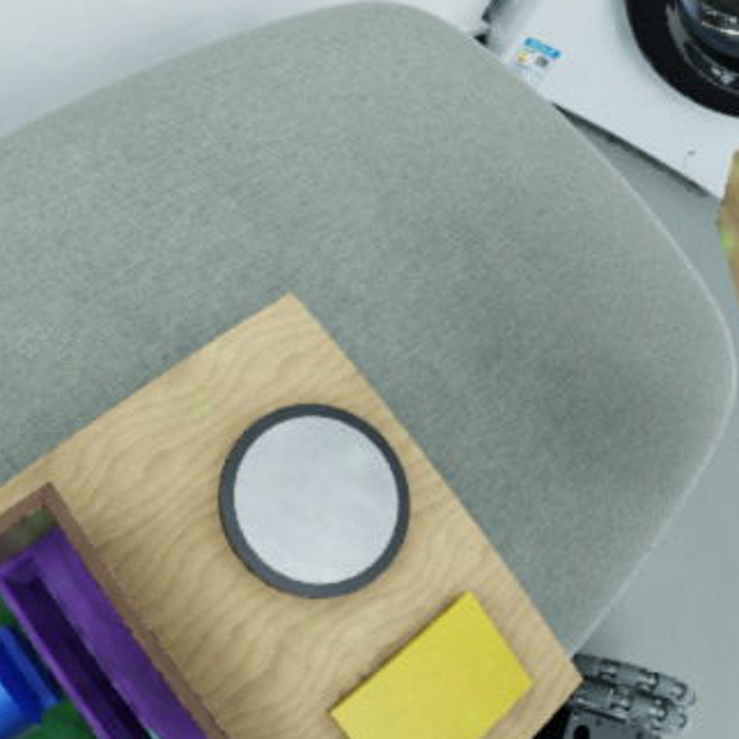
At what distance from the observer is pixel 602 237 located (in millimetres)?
484

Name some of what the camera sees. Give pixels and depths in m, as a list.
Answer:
- yellow rectangular block (439, 666): 0.210 m
- mirror (345, 483): 0.226 m

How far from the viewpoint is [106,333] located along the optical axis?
303mm

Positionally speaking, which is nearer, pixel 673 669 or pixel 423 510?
pixel 423 510

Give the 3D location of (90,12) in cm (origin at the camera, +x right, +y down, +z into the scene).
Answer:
(-24.0, -35.6, 49.7)

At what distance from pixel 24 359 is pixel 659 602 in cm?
87.4

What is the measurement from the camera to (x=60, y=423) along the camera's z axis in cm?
27.7

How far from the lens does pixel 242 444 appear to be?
0.716ft

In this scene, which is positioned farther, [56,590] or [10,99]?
[10,99]

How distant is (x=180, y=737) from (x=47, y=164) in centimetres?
35.1

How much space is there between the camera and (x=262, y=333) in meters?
0.243

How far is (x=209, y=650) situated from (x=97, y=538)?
5.5 centimetres

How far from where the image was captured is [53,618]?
16.3 centimetres

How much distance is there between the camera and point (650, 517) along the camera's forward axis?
428mm

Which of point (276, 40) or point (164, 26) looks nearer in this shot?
point (276, 40)

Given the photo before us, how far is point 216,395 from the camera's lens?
22.7cm

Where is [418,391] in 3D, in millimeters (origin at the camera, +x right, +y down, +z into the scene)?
(28, 12, 353)

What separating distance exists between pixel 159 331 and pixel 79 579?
18.7cm
